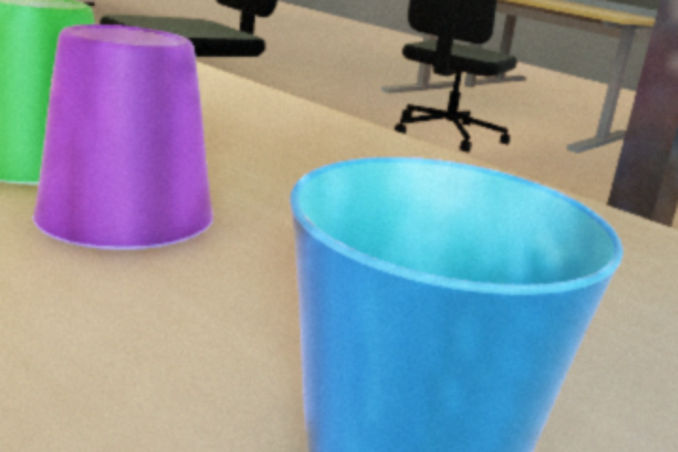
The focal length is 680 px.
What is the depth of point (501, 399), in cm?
13.8
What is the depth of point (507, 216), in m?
0.191
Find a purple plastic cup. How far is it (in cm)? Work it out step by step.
Position in the image: (153, 156)
Opposite edges: (118, 249), (149, 28)
Span in the image = sqrt((149 - 118)^2 + (249 - 28)^2) = 223 px
Actual span: about 9.9 cm
Distance = focal length * actual span / span in the image = 680 * 9.9 / 223 = 30.2 cm
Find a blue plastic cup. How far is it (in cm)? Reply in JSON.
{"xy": [399, 333], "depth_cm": 12.9}
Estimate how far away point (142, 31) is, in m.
0.309
